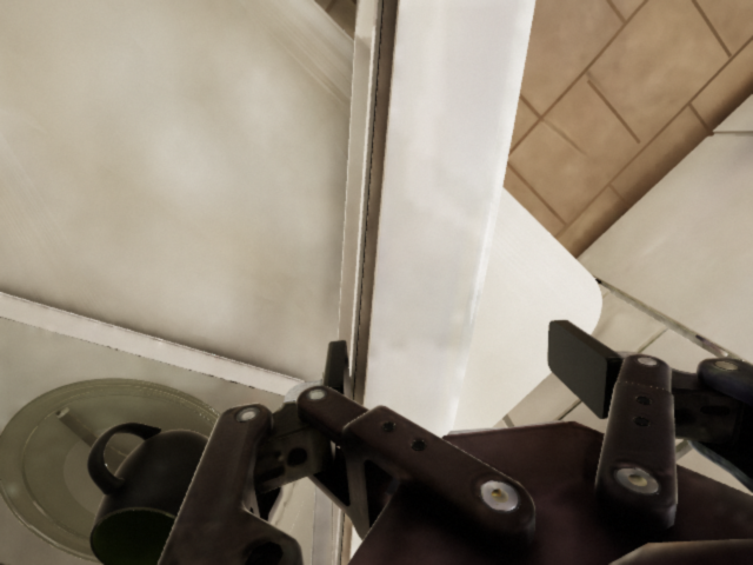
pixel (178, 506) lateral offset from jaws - left 19.8 cm
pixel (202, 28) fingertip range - 36.5 cm
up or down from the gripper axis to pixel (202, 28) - up
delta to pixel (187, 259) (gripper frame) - left 21.9 cm, down 2.0 cm and forward 27.2 cm
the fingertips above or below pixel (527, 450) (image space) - above
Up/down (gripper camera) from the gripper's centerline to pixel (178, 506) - down
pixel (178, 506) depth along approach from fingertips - 13.5 cm
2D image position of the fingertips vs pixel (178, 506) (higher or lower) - higher
